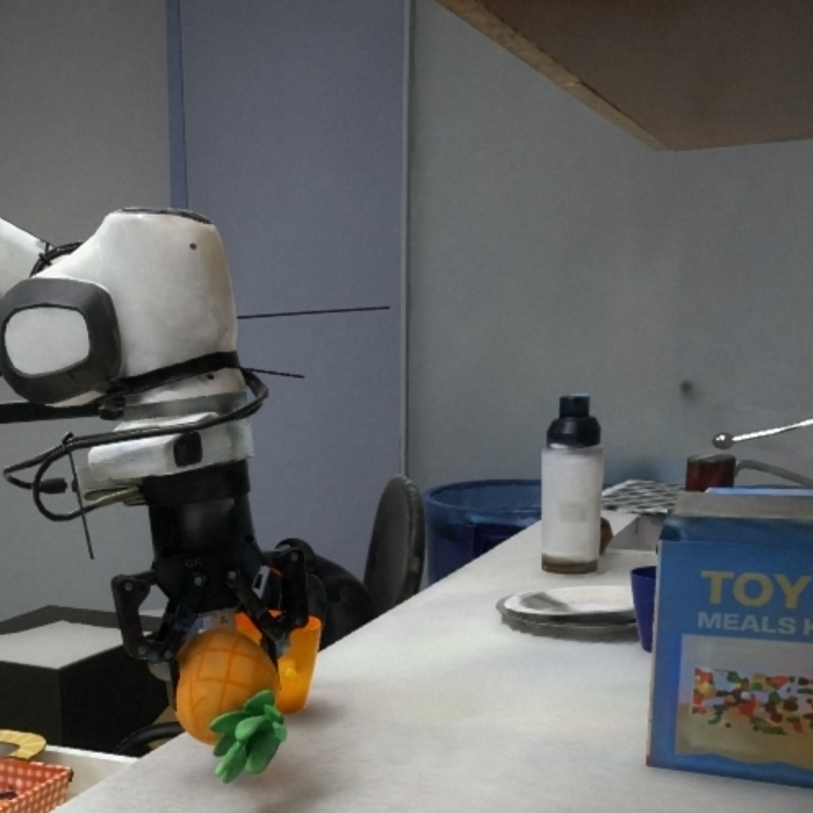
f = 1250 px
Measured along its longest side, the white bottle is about 0.23 m.
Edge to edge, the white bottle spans 0.08 m.
